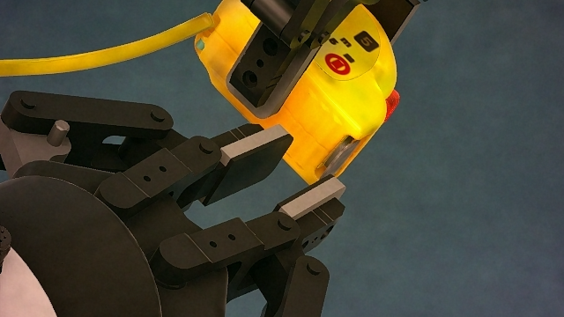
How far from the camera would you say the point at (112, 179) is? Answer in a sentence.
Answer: The camera is separated from the point at (112, 179) by 56.6cm.
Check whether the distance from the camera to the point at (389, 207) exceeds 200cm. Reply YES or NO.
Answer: NO
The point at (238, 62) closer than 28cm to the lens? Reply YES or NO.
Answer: NO
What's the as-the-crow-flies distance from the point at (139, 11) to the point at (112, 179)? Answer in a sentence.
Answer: The point at (112, 179) lies at a distance from the point at (139, 11) of about 34.0cm.
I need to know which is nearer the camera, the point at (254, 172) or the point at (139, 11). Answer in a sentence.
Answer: In the depth comparison of the point at (254, 172) and the point at (139, 11), the closer one is the point at (254, 172).
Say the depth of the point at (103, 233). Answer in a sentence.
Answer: The z-distance from the camera to the point at (103, 233) is 51.8cm.
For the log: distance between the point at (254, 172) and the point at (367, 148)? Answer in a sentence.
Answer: The point at (254, 172) and the point at (367, 148) are 23.4cm apart.
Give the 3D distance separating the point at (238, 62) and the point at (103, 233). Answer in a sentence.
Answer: distance from the point at (238, 62) to the point at (103, 233) is roughly 16.5cm
